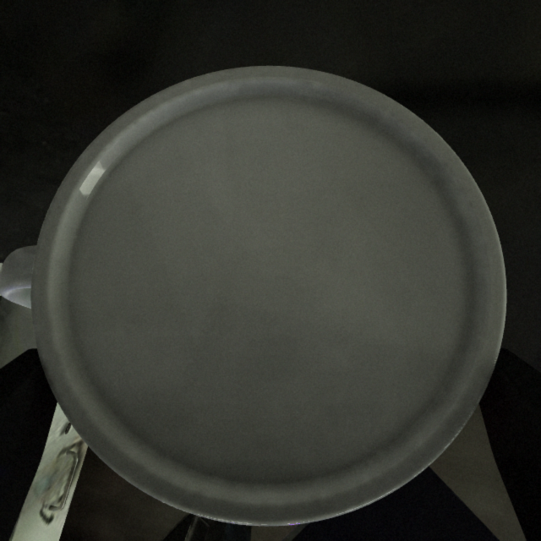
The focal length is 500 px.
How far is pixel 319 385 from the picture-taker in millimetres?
94

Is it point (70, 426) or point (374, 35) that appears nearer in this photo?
point (374, 35)

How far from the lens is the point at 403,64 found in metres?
0.33

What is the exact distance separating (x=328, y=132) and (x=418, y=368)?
0.05m

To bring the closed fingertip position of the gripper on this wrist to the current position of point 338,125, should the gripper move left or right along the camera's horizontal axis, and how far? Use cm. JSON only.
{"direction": "right", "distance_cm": 1.7}

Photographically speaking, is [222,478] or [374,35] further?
[374,35]

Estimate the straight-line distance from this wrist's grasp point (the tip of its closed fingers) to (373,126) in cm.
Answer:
5.7

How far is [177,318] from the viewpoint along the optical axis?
0.10 m

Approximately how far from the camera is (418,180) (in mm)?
105

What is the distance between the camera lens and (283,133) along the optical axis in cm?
10.8

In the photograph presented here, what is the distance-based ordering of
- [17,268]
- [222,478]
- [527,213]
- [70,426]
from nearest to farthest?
[222,478]
[17,268]
[527,213]
[70,426]

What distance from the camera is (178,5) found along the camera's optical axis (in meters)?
0.33

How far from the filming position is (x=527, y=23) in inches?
13.07

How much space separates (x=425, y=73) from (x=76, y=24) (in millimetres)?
234

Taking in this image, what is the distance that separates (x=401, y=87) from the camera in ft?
1.08

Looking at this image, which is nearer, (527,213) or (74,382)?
(74,382)

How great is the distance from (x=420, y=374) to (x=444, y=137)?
0.27m

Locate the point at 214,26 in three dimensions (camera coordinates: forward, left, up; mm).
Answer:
(333, 37, 162)

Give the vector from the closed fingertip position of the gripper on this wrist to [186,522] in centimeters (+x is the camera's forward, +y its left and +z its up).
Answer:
(94.1, 17.2, -50.5)

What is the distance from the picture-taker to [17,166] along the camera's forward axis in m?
0.33

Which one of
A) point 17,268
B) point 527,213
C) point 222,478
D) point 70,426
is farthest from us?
point 70,426

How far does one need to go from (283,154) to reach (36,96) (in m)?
0.29

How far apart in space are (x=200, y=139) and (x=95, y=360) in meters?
0.05

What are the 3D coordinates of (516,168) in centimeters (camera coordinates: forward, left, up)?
(32.3, -15.9, 6.6)

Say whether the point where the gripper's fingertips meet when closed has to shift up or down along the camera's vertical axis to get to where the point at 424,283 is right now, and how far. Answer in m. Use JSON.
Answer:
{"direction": "up", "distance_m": 0.017}

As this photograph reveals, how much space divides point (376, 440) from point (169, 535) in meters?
1.11

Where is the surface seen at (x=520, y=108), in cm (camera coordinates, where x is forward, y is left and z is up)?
(32.7, -16.3, 10.6)
